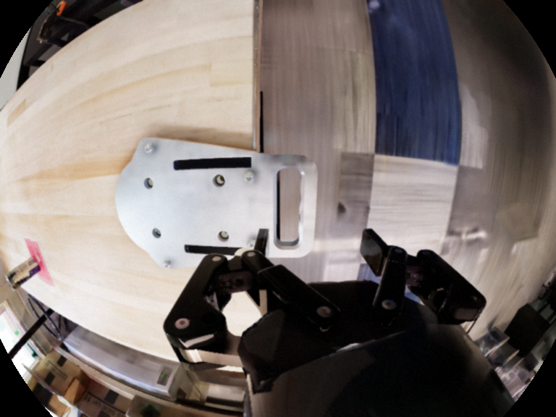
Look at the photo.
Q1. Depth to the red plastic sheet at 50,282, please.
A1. Approximately 0.347 meters.

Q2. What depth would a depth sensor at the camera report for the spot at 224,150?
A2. Approximately 0.224 meters.

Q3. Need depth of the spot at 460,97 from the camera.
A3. Approximately 0.806 meters.

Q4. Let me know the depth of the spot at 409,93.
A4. Approximately 0.836 meters.

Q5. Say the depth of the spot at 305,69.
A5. Approximately 0.831 meters.

